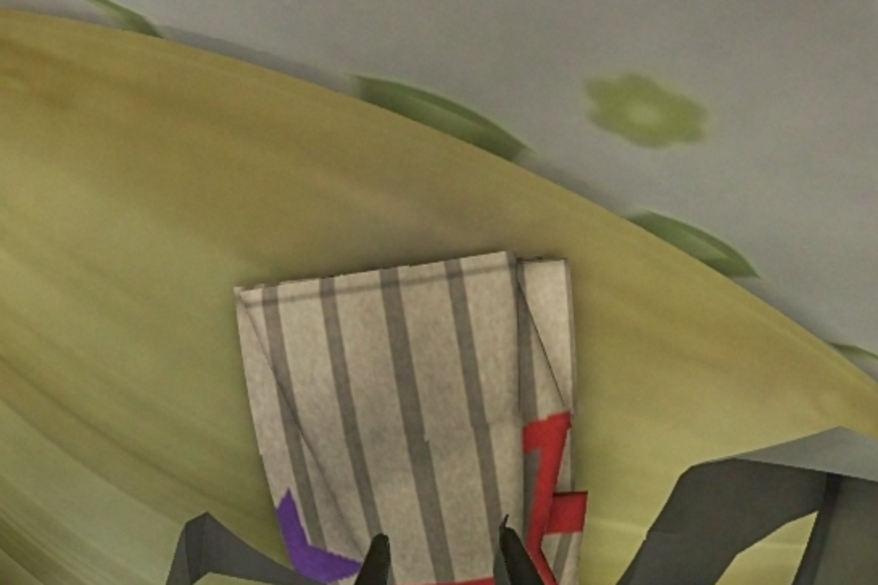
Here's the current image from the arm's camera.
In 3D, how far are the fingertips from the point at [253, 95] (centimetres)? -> 20.2
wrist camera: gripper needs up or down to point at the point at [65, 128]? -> up
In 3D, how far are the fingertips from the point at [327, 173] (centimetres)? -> 15.7
